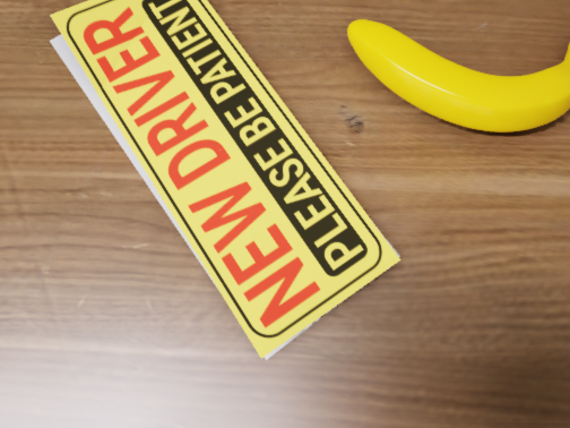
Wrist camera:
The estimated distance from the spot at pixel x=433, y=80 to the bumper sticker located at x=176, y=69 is 0.174 metres.
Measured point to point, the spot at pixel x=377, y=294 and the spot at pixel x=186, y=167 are 0.145 metres apart.
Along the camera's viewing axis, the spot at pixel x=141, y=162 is 0.361 metres out.
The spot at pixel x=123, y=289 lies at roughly 0.342 metres from the camera.
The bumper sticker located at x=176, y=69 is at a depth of 0.380 metres.
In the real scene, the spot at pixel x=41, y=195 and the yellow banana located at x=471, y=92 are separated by 0.277 metres, point to point.
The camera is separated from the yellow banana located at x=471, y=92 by 0.331 metres.
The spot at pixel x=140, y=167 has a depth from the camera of 0.363 metres.
